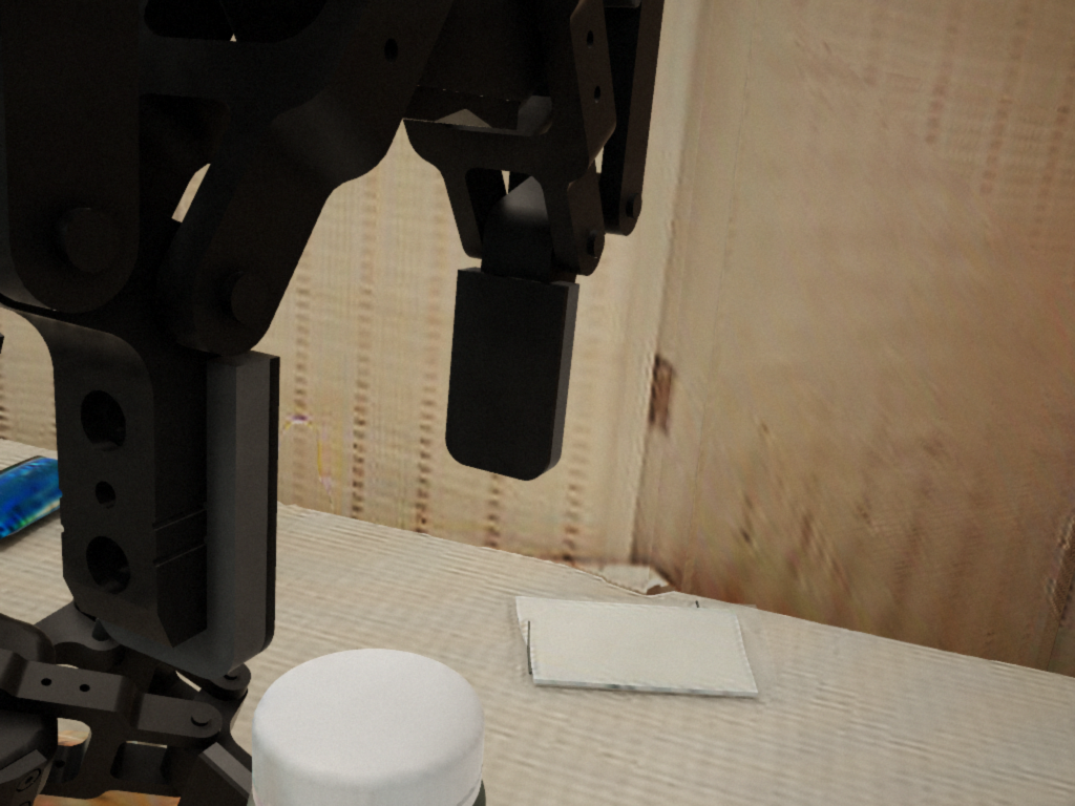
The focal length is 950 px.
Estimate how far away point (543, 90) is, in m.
0.183
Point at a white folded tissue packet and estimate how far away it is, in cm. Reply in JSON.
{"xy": [697, 645], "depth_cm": 54.8}
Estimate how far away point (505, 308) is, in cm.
17.4
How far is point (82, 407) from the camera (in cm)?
9.8
